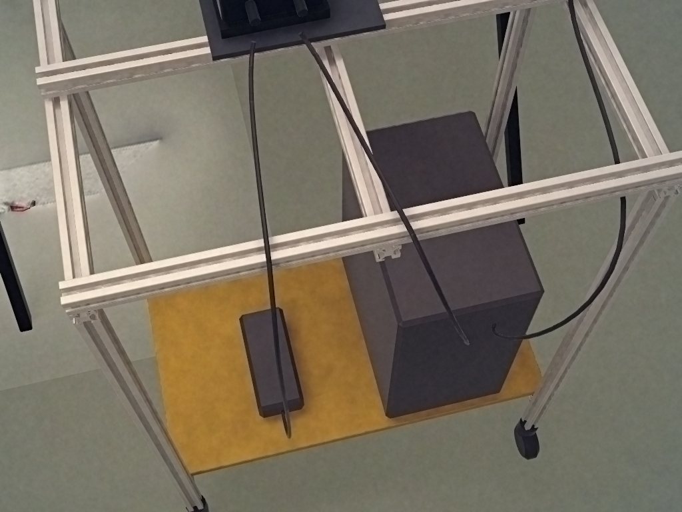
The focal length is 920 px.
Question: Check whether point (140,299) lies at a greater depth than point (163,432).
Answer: no

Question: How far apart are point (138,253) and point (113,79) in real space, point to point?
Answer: The straight-line distance between point (138,253) and point (113,79) is 46.8 cm.

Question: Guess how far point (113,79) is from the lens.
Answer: The distance between the camera and point (113,79) comes out to 79.0 cm.

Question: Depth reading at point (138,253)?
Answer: Judging by eye, point (138,253) is 122.8 cm from the camera.

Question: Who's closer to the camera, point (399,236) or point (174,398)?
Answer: Comparing how far point (399,236) and point (174,398) are from the camera, the nearer is point (399,236).

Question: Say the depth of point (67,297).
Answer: The distance from the camera to point (67,297) is 67.7 cm.

